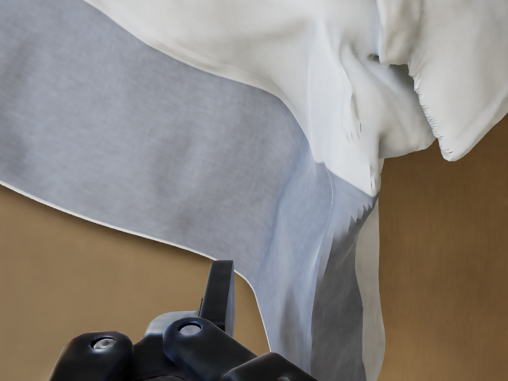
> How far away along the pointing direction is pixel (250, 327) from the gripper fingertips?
5.1 centimetres.
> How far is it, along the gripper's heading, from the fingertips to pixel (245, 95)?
6.2 centimetres.
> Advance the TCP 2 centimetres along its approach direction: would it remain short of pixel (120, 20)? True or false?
True.
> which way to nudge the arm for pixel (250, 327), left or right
Left.
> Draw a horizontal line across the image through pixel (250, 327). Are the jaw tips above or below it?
Above.
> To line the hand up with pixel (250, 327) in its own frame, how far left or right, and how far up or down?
4.1 centimetres left and 5.3 centimetres down.
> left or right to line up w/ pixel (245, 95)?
Left.
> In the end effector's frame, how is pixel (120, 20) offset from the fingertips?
9.3 centimetres left, 8.2 centimetres up and 5.6 centimetres forward.
